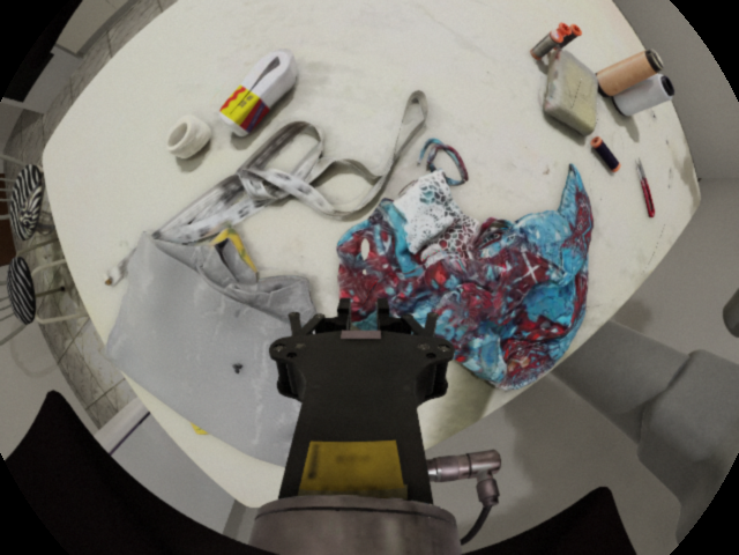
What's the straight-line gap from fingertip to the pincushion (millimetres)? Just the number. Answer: 361
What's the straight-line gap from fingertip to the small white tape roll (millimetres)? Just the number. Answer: 255
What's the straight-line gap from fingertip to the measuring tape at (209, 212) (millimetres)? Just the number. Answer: 217
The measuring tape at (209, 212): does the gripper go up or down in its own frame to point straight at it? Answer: up
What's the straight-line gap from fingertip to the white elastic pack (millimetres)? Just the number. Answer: 236
